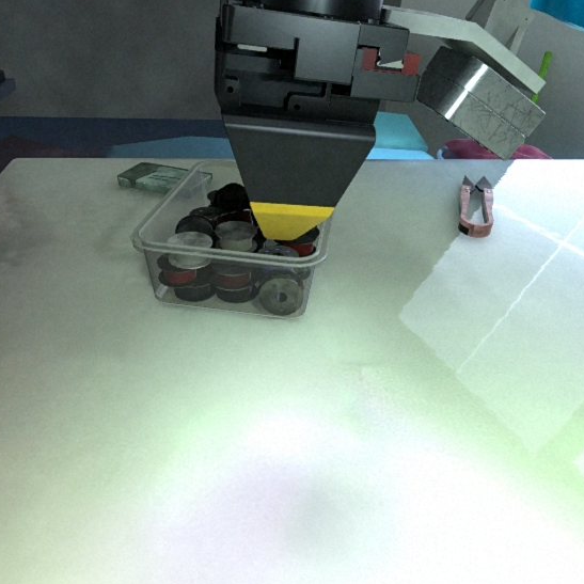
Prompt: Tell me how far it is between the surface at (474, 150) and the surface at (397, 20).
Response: around 142.9 cm

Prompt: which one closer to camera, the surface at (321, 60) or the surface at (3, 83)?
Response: the surface at (321, 60)

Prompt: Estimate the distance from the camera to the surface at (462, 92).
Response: around 18.7 cm

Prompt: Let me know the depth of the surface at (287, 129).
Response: around 18.8 cm

